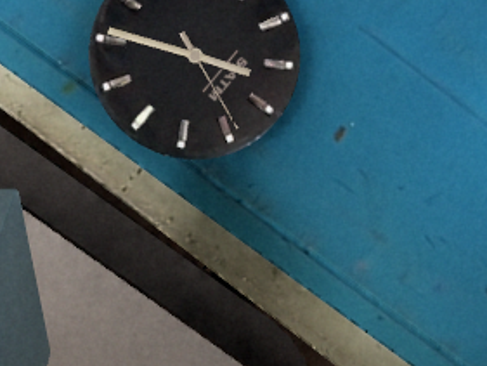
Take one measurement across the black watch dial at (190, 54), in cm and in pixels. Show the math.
Real size ≈ 3.4 cm
Opposite edges: (88, 54), (299, 54)
Size in pixels = 299 − 88 = 211 px
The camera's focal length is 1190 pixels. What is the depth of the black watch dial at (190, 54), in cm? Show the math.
Distance from the camera = focal length × real size / size in pixels = 1190 × 3.4 / 211 = 19.2 cm
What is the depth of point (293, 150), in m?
0.197
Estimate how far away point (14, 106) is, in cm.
19.6
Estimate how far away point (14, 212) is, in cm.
14.1
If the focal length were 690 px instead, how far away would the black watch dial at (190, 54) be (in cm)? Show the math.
Distance from the camera = focal length × real size / size in pixels = 690 × 3.4 / 211 = 11.1 cm
